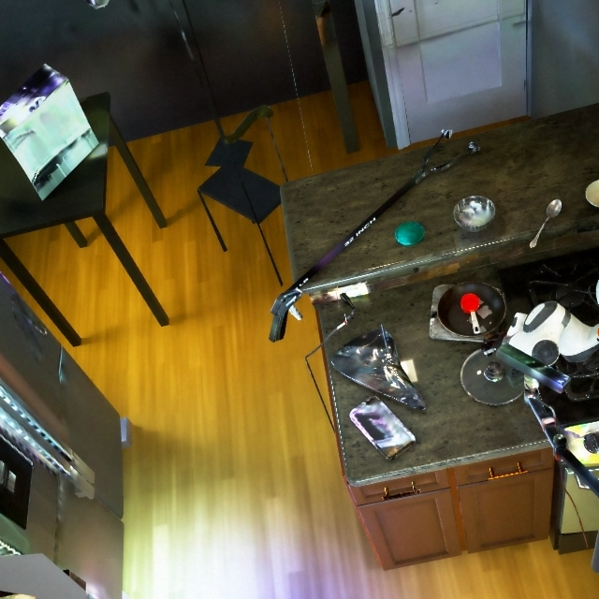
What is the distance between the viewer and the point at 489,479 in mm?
2249

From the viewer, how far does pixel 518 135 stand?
8.469 feet

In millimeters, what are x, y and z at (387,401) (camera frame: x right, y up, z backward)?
(253, -296, -2313)

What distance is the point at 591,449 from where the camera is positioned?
211.9 centimetres

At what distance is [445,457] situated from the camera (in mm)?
2174

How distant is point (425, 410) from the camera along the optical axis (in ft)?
7.449

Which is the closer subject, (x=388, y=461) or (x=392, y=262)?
(x=388, y=461)

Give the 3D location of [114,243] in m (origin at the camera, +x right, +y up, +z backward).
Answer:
(-0.778, 0.234, -3.374)

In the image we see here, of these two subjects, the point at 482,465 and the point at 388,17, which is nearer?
the point at 482,465

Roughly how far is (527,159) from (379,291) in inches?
24.39

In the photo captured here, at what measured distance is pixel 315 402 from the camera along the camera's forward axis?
11.235ft

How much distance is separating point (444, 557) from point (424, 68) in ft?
7.490

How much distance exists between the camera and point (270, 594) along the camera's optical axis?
298.2 centimetres

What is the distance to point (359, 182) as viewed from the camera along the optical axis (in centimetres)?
262.3

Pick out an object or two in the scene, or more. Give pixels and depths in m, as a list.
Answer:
- shiny crumpled bag (374,363): 2.368 m
- steel mixing bowl (465,214): 2.421 m
- stovetop grate (555,270): 2.418 m
- frying pan (458,326): 2.399 m
- cupboard door (528,494): 2.449 m

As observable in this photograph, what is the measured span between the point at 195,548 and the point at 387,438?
127.2 centimetres

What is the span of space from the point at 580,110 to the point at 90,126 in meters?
1.945

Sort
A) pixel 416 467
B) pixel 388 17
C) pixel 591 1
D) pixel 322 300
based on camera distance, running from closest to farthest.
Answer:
pixel 416 467 → pixel 322 300 → pixel 591 1 → pixel 388 17
